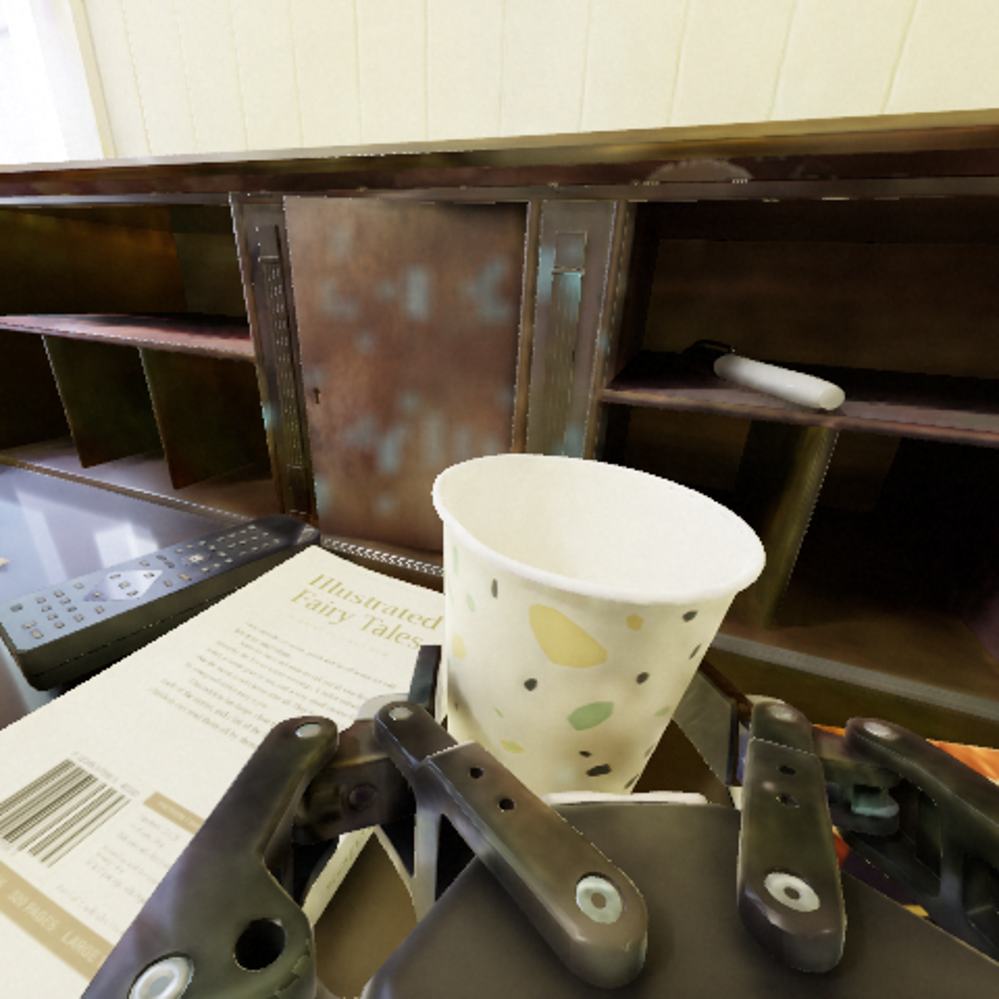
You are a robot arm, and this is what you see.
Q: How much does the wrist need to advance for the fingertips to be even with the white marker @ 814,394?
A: 0.074 meters.
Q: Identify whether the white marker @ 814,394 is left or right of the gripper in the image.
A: Right.
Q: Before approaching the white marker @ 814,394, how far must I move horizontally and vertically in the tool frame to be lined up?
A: Right by 0.140 meters and up by 0.098 meters.
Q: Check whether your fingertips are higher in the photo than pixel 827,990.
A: Yes.
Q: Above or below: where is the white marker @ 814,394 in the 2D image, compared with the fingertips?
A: Above.
